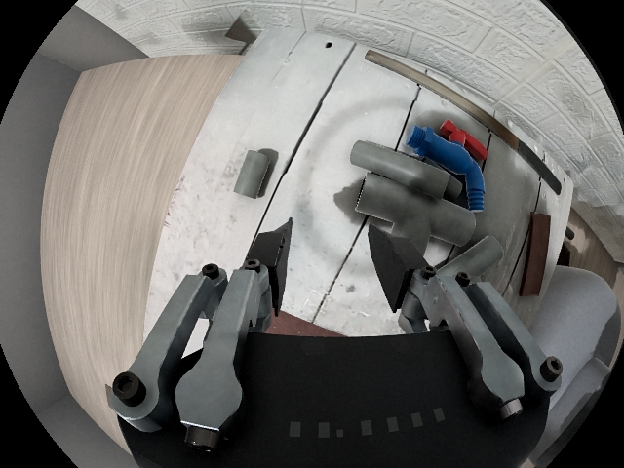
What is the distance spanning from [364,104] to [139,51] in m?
0.857

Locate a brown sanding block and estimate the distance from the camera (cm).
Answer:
(533, 262), 16.1 cm

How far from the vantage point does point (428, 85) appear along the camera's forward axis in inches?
6.70

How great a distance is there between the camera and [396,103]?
0.178m

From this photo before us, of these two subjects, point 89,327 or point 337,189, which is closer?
point 337,189

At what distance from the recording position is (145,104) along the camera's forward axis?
0.496m

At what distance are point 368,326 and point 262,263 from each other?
157 mm

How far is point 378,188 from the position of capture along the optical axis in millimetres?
156

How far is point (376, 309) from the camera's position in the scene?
0.635 feet

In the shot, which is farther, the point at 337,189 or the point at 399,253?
the point at 337,189

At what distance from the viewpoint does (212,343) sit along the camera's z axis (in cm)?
3.5

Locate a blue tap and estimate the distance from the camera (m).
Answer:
[449, 152], 0.154 m

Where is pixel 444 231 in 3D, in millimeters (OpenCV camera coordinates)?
(101, -2, 155)

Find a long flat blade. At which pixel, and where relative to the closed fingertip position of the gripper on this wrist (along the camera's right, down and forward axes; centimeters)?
(460,98), offset (13.9, -13.1, 3.2)

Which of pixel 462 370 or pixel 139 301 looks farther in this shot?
pixel 139 301

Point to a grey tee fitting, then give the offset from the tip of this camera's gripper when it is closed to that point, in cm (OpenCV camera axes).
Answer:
(386, 197), offset (4.3, -2.1, 2.1)

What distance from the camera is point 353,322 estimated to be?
197mm

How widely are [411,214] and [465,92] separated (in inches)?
6.28

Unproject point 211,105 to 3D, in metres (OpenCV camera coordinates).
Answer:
(-0.252, -0.321, 0.469)

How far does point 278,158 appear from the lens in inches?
7.70

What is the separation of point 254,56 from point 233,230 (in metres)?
0.193
